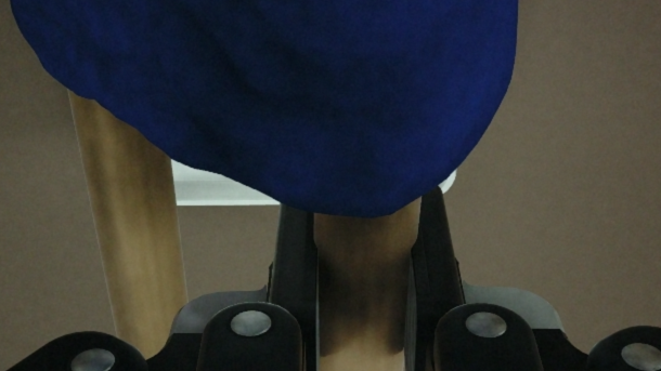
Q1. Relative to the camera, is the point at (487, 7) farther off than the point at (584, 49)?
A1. No

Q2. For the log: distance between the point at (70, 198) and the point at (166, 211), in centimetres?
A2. 17.0

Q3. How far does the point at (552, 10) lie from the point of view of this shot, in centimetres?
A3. 27.1

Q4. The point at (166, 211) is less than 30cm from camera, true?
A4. Yes

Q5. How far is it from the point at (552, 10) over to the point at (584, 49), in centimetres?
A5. 1.8

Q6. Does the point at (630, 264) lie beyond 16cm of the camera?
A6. Yes

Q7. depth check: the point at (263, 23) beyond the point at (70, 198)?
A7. No

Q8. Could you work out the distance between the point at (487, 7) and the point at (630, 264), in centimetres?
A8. 26.1

